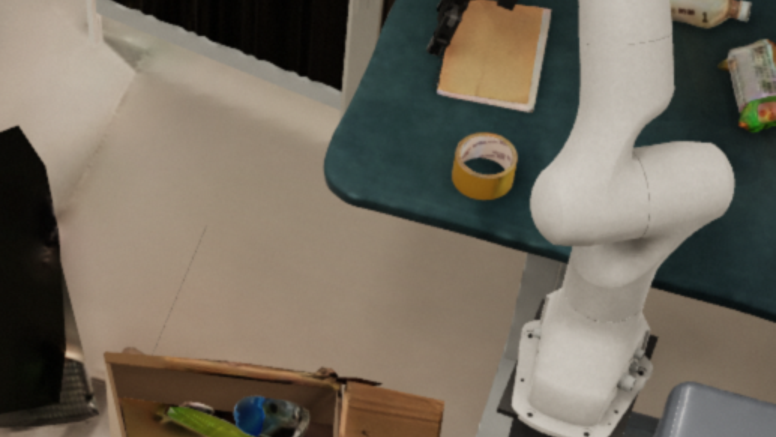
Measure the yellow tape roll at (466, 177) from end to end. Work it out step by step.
Physical span ≈ 10.2 cm
Endpoints: (477, 199), (490, 133)
Apparent span = √((490 − 477)² + (199 − 133)²) = 67 px
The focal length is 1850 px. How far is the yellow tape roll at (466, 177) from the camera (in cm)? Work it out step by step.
Depth = focal length × physical span ÷ apparent span = 1850 × 10.2 ÷ 67 = 281.6 cm
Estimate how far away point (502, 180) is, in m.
2.69
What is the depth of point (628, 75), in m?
2.19
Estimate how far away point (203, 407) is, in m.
3.03
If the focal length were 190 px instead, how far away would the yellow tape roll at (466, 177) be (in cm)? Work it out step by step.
Depth = focal length × physical span ÷ apparent span = 190 × 10.2 ÷ 67 = 28.9 cm
